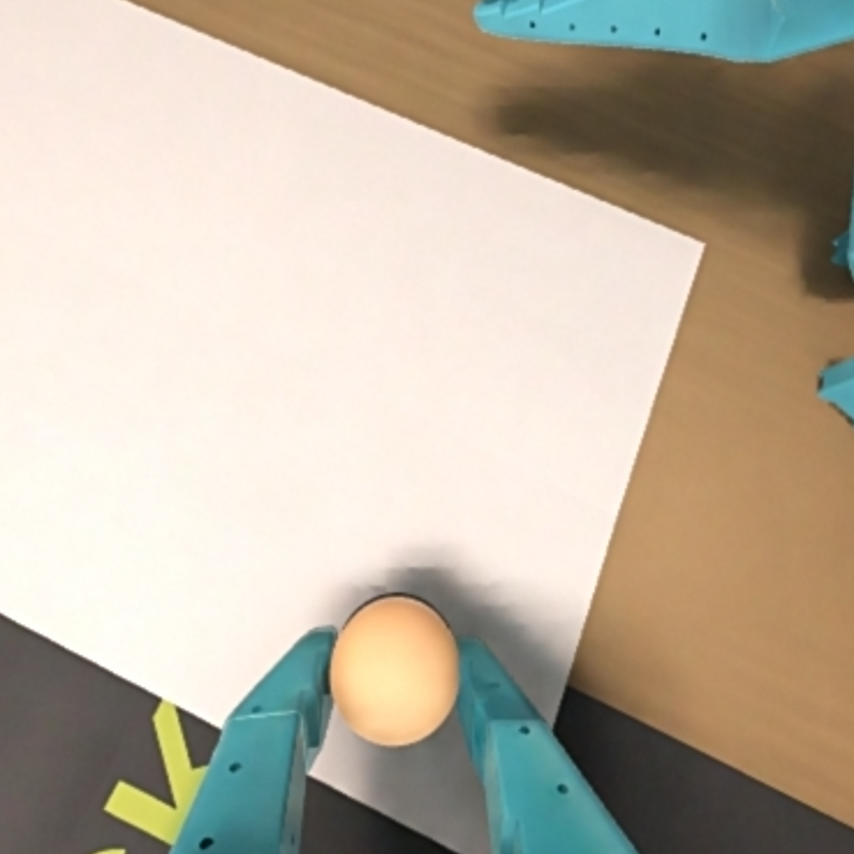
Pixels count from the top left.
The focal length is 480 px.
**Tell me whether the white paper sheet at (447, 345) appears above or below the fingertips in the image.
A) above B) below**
A) above

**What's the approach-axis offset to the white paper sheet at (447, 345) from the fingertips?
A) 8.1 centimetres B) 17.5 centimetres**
A) 8.1 centimetres

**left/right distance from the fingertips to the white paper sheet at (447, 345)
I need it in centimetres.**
1.7 centimetres to the right

